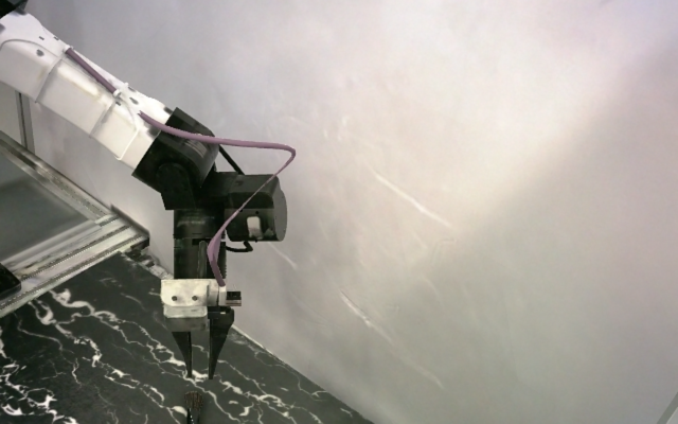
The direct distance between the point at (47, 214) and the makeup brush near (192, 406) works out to 45.6 cm.
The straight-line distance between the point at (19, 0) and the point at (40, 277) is 46.6 cm.
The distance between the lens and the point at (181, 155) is 69.8 cm.
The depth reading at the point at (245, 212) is 74.4 cm.
